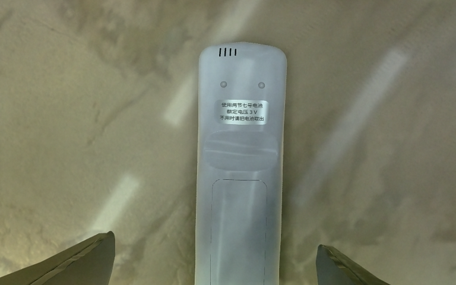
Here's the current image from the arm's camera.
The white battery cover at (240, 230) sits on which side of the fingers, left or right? Right
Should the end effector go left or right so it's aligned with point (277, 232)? Right
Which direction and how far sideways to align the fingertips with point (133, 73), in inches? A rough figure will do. Left 2in
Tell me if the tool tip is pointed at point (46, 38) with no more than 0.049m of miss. No
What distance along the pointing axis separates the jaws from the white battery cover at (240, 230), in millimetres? 28mm
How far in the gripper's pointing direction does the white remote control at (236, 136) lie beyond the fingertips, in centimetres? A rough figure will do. 6cm
